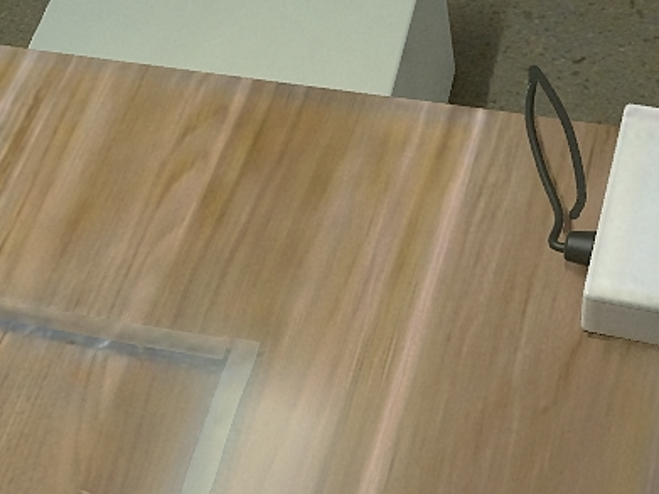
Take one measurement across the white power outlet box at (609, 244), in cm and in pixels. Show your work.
Physical size ≈ 14.5 cm
Opposite edges: (595, 333), (633, 104)
Size in pixels = √((633 − 595)² + (333 − 104)²) = 232 px
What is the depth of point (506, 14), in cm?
204.0
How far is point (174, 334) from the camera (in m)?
0.79
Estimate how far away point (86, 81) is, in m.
0.92
